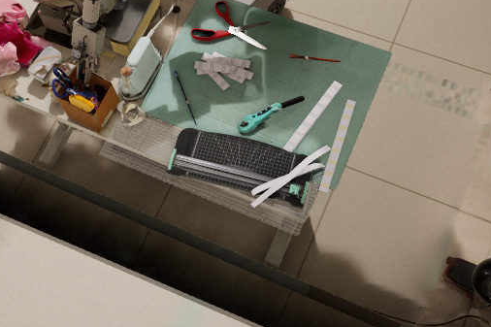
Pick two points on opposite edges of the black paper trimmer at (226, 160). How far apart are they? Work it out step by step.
Actual size ≈ 31.8 cm
Edges: (173, 149), (286, 174)
Size in pixels = sqrt((286 - 173)^2 + (174 - 149)^2) = 116 px
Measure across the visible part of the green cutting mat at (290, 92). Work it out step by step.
Actual size ≈ 59.6 cm
Edges: (172, 45), (363, 122)
Size in pixels = sqrt((363 - 172)^2 + (122 - 45)^2) = 206 px
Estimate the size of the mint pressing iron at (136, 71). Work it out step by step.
Actual size ≈ 16.5 cm
Edges: (124, 93), (152, 44)
Size in pixels = sqrt((152 - 124)^2 + (93 - 44)^2) = 56 px
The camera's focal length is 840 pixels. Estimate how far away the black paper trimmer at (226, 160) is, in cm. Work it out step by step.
Depth = focal length * actual size / size in pixels = 840 * 31.8 / 116 = 230.3 cm
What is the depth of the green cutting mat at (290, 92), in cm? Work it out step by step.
Depth = focal length * actual size / size in pixels = 840 * 59.6 / 206 = 243.0 cm
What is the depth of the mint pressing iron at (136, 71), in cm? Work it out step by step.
Depth = focal length * actual size / size in pixels = 840 * 16.5 / 56 = 247.5 cm
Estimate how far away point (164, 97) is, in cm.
245.4
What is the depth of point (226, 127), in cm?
237.6
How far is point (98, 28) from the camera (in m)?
2.269
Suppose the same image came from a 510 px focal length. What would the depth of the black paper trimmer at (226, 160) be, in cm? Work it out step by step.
Depth = focal length * actual size / size in pixels = 510 * 31.8 / 116 = 139.8 cm
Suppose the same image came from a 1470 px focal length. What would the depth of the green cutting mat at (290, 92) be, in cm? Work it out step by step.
Depth = focal length * actual size / size in pixels = 1470 * 59.6 / 206 = 425.3 cm
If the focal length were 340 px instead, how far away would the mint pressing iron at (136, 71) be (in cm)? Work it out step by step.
Depth = focal length * actual size / size in pixels = 340 * 16.5 / 56 = 100.2 cm
